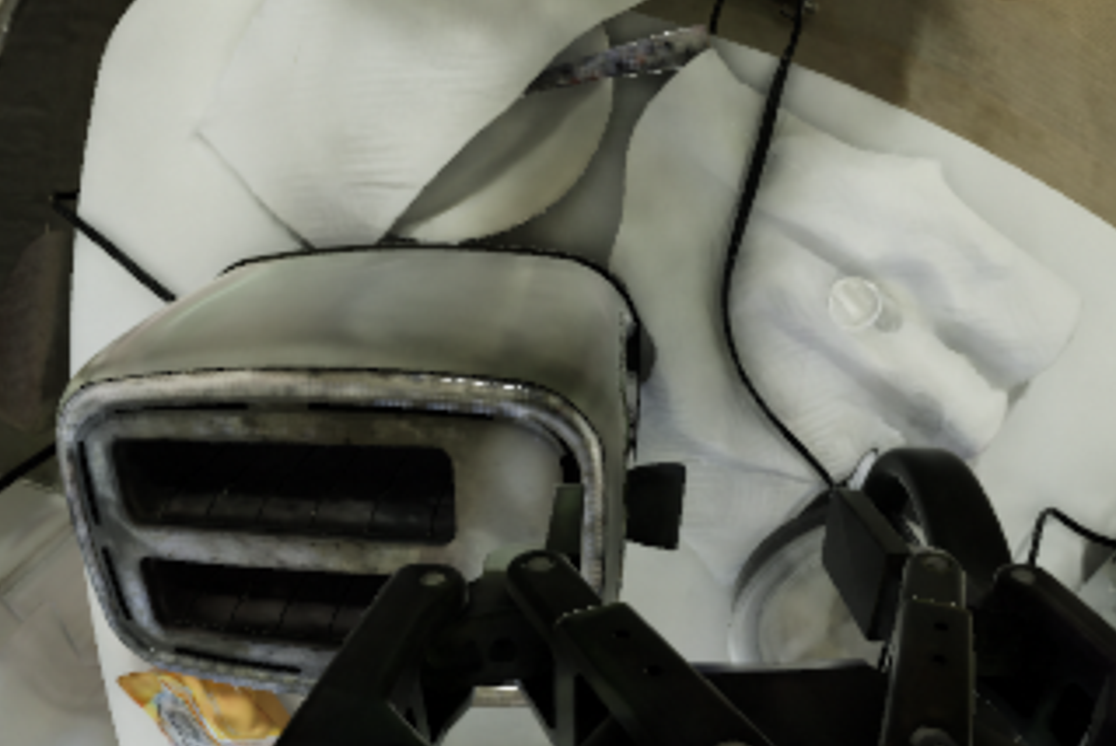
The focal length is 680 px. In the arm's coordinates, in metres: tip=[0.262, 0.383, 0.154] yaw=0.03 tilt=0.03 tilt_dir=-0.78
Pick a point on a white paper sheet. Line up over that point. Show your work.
White paper sheet: pixel (400, 26)
Going straight down, the gripper lands at: (638, 341)
Error right in the image ≈ -0.126 m
Error up in the image ≈ 0.171 m
Image right, in the arm's axes = (cos(yaw), sin(yaw)) = (cos(0.03), sin(0.03)) = (1.000, 0.030)
Image up, in the arm's axes = (-sin(yaw), cos(yaw)) = (-0.030, 1.000)
Move = error right · image right + error up · image up = -0.126 · (1.000, 0.030) + 0.171 · (-0.030, 1.000) = (-0.131, 0.167) m
Target = tip + move = (0.262, 0.383) + (-0.131, 0.167) = (0.131, 0.550) m
Distance to move = √((-0.131)² + 0.167²) = 0.212 m
Lined up to begin with (within 0.02 m)? 0.212 ≥ 0.02, so no
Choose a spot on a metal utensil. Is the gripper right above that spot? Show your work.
Metal utensil: pixel (648, 54)
Going straight down, the gripper lands at: (638, 341)
Error right in the image ≈ 0.002 m
Error up in the image ≈ 0.153 m
Image right, in the arm's axes = (cos(yaw), sin(yaw)) = (cos(0.03), sin(0.03)) = (1.000, 0.030)
Image up, in the arm's axes = (-sin(yaw), cos(yaw)) = (-0.030, 1.000)
Move = error right · image right + error up · image up = 0.002 · (1.000, 0.030) + 0.153 · (-0.030, 1.000) = (-0.003, 0.153) m
Target = tip + move = (0.262, 0.383) + (-0.003, 0.153) = (0.259, 0.536) m
Distance to move = √((-0.003)² + 0.153²) = 0.153 m
Lined up (within 0.02 m)? 0.153 ≥ 0.02, so no
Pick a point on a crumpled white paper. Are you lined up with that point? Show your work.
Crumpled white paper: pixel (953, 362)
Going straight down, the gripper lands at: (638, 341)
Error right in the image ≈ 0.190 m
Error up in the image ≈ -0.004 m
Image right, in the arm's axes = (cos(yaw), sin(yaw)) = (cos(0.03), sin(0.03)) = (1.000, 0.030)
Image up, in the arm's axes = (-sin(yaw), cos(yaw)) = (-0.030, 1.000)
Move = error right · image right + error up · image up = 0.190 · (1.000, 0.030) + (-0.004) · (-0.030, 1.000) = (0.190, 0.002) m
Target = tip + move = (0.262, 0.383) + (0.190, 0.002) = (0.452, 0.385) m
Distance to move = √(0.190² + 0.002²) = 0.190 m
Lined up (within 0.02 m)? 0.190 ≥ 0.02, so no
